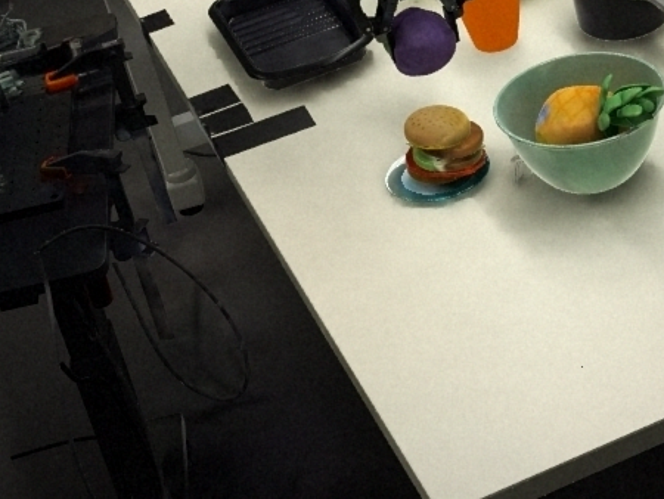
### need width of the purple plush vegetable
[m]
0.06 meters.

### Estimate the camera's range to the purple plush vegetable. [m]
1.77 meters.

